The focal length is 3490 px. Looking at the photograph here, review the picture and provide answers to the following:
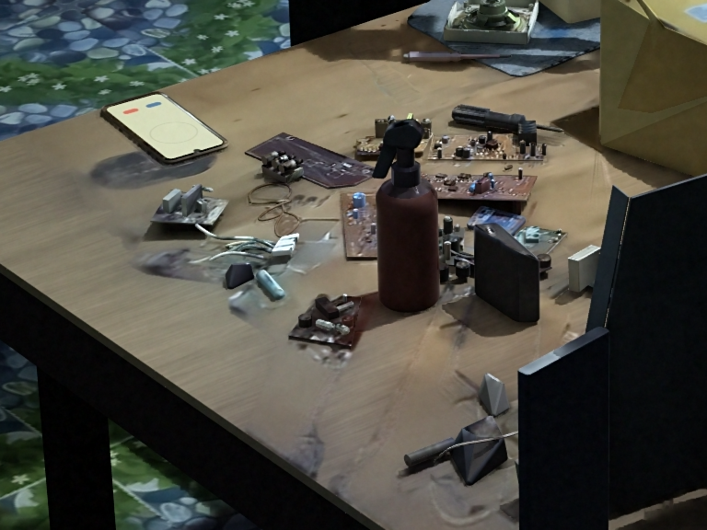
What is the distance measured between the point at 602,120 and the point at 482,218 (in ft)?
0.747

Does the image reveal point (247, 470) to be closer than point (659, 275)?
No

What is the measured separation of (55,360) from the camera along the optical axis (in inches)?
139.94

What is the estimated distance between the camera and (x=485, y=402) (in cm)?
329.0

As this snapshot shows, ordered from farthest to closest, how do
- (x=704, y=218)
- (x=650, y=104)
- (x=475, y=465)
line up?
(x=650, y=104) > (x=475, y=465) > (x=704, y=218)

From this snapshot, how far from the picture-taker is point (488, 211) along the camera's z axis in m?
3.636

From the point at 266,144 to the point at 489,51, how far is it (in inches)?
13.30

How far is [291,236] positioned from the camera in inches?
140.88

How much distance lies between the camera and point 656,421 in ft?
10.040

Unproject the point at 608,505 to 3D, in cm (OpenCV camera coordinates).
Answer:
(22.0, 20.8, 301.3)

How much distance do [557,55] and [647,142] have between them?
0.284 meters

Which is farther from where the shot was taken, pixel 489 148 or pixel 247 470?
pixel 489 148

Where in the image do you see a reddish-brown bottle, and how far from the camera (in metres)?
(405, 235), 3.417 metres

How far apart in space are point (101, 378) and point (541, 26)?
83.3cm

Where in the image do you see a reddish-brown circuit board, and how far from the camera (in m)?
[512,189], 3.647 m

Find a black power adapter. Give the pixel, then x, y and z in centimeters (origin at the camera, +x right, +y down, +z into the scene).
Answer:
[518, 273], at (16.1, 0.9, 340.6)

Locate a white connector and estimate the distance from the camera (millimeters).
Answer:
[283, 247], 3559 millimeters

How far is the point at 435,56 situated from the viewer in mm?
3972

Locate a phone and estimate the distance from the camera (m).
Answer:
(168, 126), 3.835 m

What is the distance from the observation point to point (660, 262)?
2950mm

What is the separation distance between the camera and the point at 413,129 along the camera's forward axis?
133.27 inches

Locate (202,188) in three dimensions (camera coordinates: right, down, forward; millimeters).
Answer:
(-158, -80, 3635)
